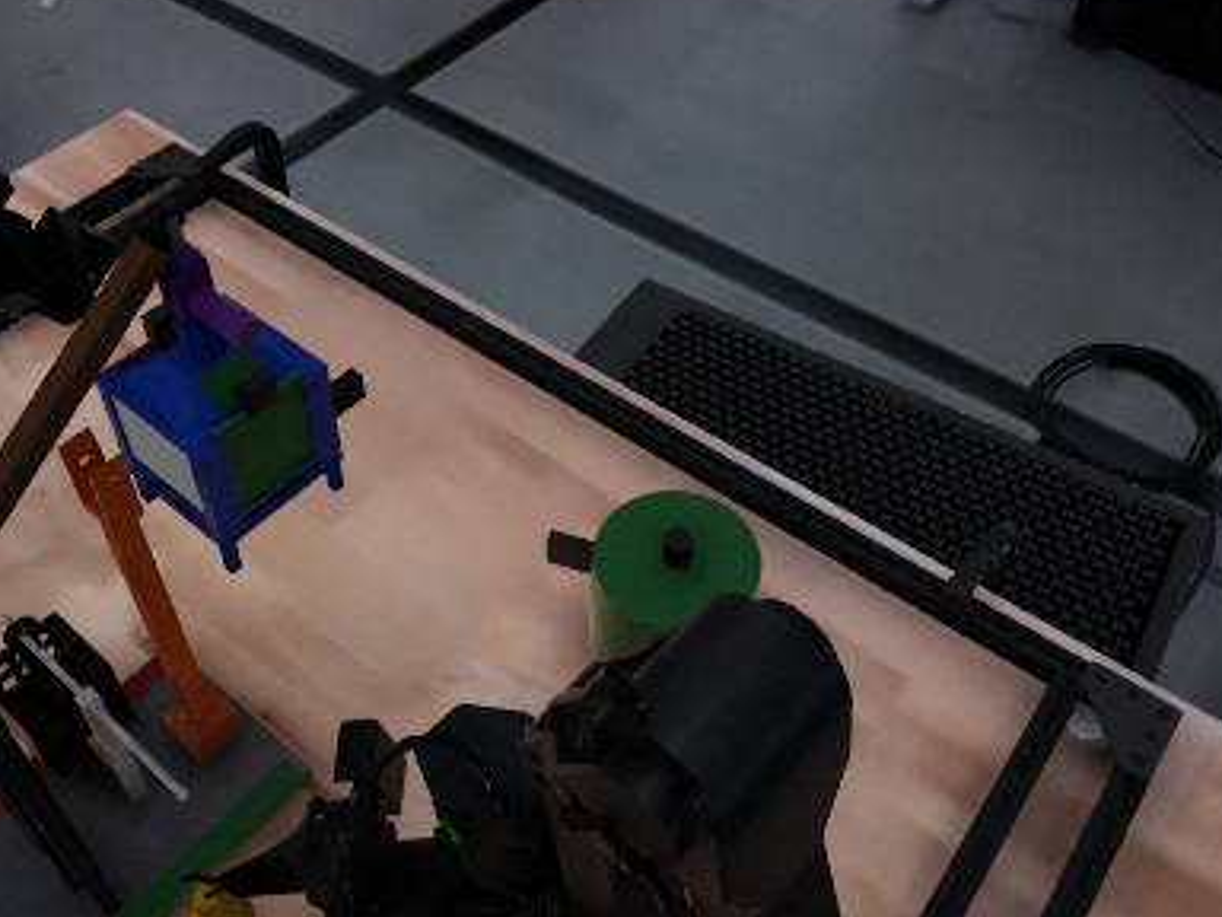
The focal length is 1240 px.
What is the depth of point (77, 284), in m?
0.606
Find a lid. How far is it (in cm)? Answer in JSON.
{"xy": [666, 581], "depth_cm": 76.8}
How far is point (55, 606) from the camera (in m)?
0.875
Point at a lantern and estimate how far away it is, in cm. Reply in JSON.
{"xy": [170, 409], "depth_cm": 61.5}
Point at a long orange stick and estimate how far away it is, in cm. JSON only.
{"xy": [170, 638], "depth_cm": 70.4}
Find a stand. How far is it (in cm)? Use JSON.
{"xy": [116, 886], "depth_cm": 72.3}
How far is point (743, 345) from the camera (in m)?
1.292
